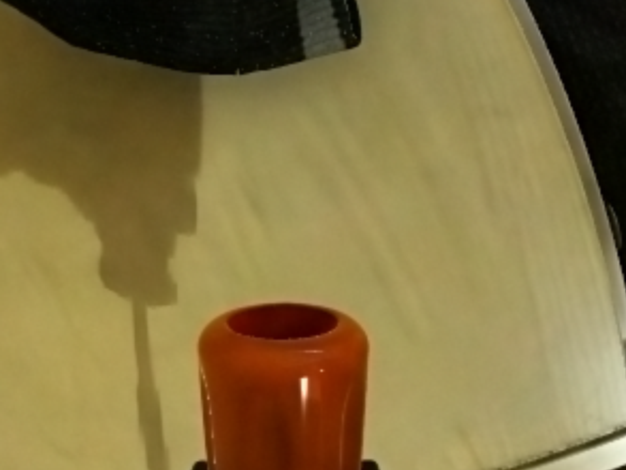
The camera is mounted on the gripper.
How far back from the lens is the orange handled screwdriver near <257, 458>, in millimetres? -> 81 millimetres.
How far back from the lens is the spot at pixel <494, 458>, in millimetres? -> 210 millimetres.
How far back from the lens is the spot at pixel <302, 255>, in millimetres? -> 210 millimetres.
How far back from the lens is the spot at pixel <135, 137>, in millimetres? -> 213 millimetres.
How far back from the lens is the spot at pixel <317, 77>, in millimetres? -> 199 millimetres.
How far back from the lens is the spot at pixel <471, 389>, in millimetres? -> 207 millimetres.
